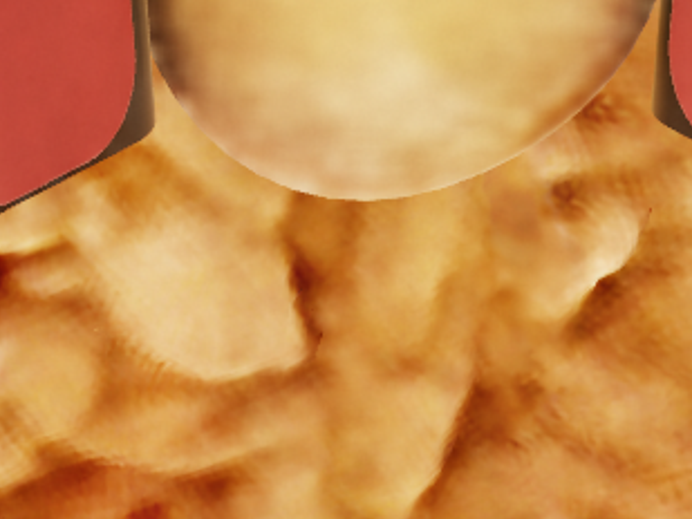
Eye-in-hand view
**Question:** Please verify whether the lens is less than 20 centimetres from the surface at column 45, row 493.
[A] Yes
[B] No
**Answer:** [B] No

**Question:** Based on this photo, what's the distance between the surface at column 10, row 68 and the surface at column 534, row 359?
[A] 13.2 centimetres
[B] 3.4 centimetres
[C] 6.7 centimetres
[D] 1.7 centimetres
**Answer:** [A] 13.2 centimetres

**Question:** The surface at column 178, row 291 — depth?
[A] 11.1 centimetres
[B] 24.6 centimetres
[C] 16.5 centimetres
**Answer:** [B] 24.6 centimetres

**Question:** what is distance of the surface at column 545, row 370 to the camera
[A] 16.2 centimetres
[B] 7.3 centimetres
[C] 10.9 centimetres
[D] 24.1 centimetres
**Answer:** [D] 24.1 centimetres

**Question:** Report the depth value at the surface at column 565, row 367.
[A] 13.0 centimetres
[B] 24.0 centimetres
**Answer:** [B] 24.0 centimetres

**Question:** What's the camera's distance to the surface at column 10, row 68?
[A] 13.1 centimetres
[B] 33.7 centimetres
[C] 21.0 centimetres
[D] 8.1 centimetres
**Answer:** [A] 13.1 centimetres

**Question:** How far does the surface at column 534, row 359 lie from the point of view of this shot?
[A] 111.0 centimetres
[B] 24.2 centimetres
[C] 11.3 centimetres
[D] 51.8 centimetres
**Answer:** [B] 24.2 centimetres

